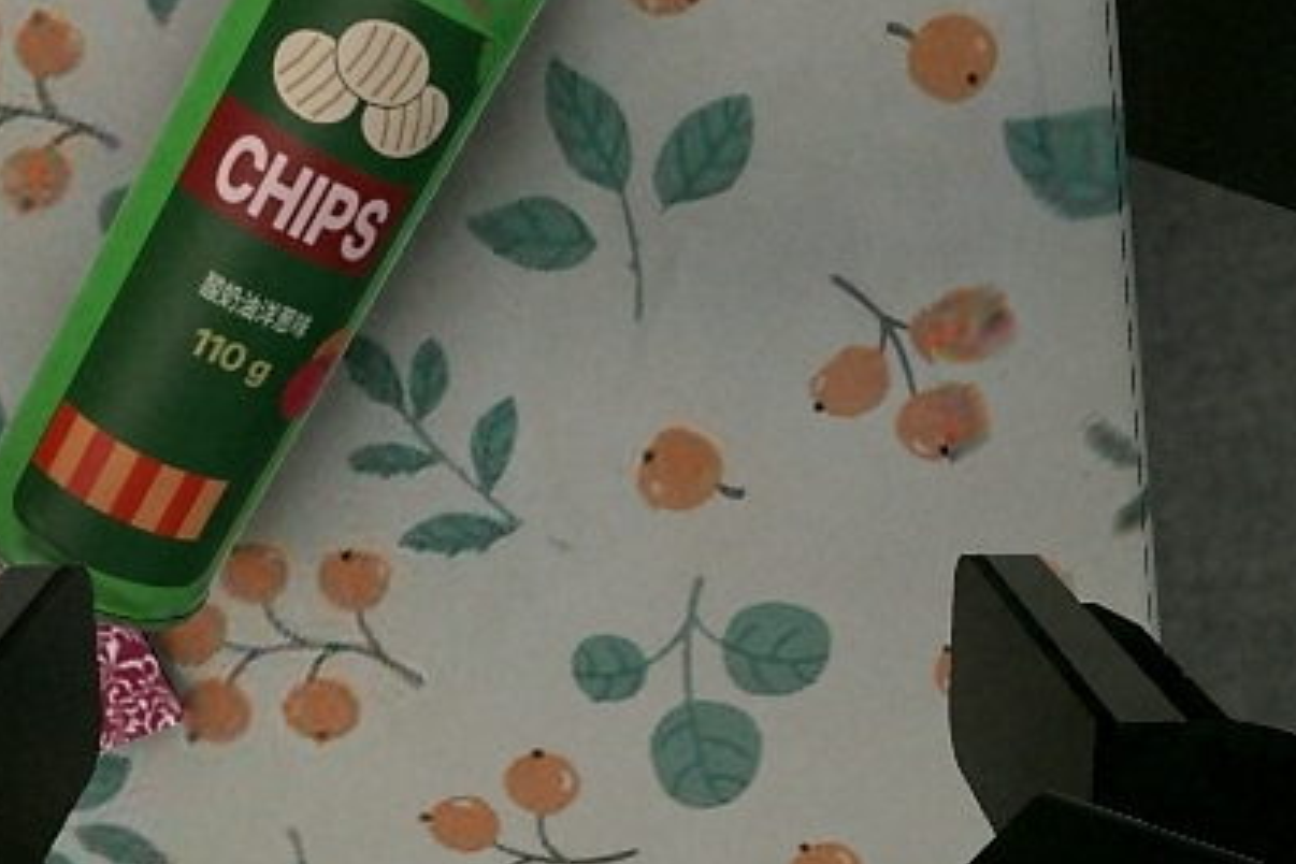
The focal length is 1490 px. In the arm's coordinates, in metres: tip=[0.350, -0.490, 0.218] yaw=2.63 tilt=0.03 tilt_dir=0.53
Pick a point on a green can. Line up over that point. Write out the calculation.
Green can: pixel (153, 478)
Spot straight below the gripper: (542, 214)
Offset right in the image: about -0.093 m
Offset up in the image: about -0.051 m
Image right, in the arm's axes = (cos(yaw), sin(yaw)) = (cos(2.63), sin(2.63)) = (-0.872, 0.490)
Image up, in the arm's axes = (-sin(yaw), cos(yaw)) = (-0.490, -0.872)
Move = offset right * image right + offset up * image up = -0.093 * (-0.872, 0.490) + (-0.051) * (-0.490, -0.872) = (0.106, -0.001) m
Target = tip + move = (0.350, -0.490) + (0.106, -0.001) = (0.456, -0.491) m
Distance to move = sqrt(0.106^2 + (-0.001)^2) = 0.106 m
Lined up before moving (within 0.02 m)? 0.106 >= 0.02, so no
